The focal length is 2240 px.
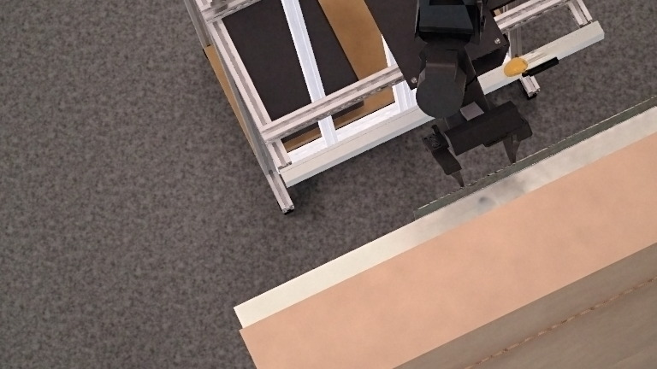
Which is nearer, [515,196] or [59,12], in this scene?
[515,196]

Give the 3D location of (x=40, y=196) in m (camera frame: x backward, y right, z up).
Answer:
(-3.623, -0.466, -0.019)

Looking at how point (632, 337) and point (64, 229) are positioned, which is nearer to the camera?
point (632, 337)

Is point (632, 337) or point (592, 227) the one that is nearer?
point (592, 227)

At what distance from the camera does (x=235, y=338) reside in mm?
3510

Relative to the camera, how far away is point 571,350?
2.583 metres

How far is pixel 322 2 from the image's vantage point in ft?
11.782

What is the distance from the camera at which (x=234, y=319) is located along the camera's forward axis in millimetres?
3520

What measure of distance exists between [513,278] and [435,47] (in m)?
0.434

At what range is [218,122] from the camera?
11.922 feet

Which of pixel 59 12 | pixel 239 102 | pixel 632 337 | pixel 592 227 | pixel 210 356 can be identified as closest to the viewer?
pixel 592 227

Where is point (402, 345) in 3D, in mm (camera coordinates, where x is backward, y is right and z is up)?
(-2337, 77, -169)

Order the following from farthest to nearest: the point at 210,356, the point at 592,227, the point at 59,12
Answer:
the point at 59,12
the point at 210,356
the point at 592,227

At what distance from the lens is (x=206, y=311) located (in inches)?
138.95

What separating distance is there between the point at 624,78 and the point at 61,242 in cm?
94.1

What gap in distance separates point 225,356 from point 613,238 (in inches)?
49.50

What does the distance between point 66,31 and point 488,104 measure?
113.0cm

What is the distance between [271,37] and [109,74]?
1.142 ft

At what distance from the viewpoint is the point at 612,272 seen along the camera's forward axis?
237.6cm

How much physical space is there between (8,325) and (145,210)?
0.932 feet

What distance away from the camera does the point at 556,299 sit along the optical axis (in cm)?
237.1

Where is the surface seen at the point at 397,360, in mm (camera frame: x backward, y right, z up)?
(-2332, 72, -183)

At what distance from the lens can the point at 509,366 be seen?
8.279 feet
